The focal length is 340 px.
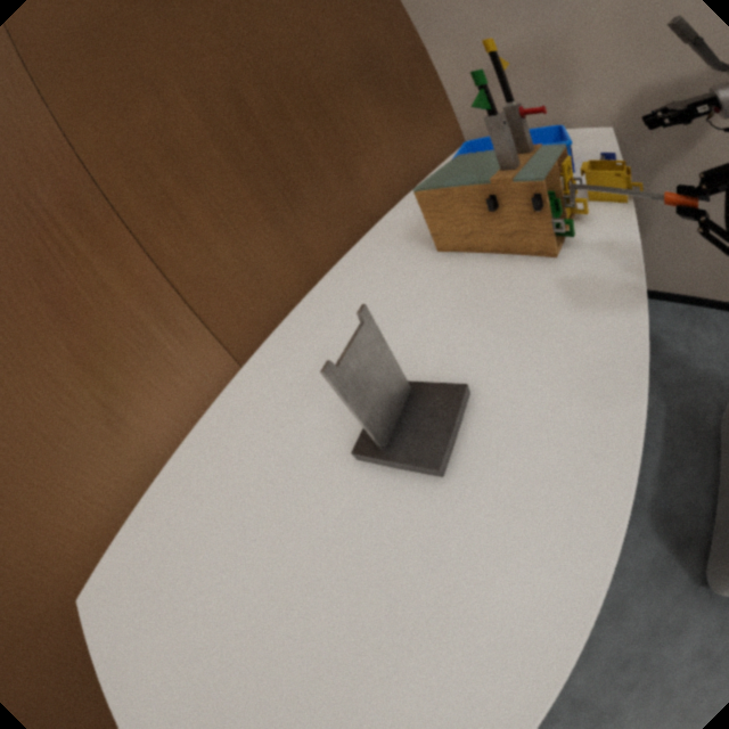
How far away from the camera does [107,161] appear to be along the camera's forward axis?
28.8cm

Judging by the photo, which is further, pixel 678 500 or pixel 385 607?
pixel 678 500

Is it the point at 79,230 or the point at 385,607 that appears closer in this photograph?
the point at 385,607

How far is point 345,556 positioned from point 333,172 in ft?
1.984

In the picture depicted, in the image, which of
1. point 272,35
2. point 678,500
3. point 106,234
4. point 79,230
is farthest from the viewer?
point 678,500

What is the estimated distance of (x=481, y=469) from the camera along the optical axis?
0.755 feet

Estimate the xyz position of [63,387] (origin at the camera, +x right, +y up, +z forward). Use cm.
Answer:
(-36.2, -2.8, 29.8)

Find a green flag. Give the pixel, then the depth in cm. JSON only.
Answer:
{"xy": [480, 81], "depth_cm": 26.2}

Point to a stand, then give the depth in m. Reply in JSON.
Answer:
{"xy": [373, 393], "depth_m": 0.250}

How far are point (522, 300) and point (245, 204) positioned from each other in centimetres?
40.4

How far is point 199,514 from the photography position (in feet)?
1.043

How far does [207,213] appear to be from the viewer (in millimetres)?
412

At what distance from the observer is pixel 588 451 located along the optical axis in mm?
198

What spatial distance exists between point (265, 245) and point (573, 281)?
42.8 centimetres

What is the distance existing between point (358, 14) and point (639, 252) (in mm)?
821

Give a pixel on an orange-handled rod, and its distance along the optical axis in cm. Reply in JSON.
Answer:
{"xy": [691, 201], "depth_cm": 17.2}

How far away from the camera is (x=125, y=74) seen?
10.23 inches

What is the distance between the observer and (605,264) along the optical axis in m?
0.306

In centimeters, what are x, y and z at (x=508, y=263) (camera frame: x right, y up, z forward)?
(17.7, 12.4, 38.3)

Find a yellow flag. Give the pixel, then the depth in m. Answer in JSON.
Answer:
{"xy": [498, 65], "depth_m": 0.282}

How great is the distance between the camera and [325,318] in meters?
0.479
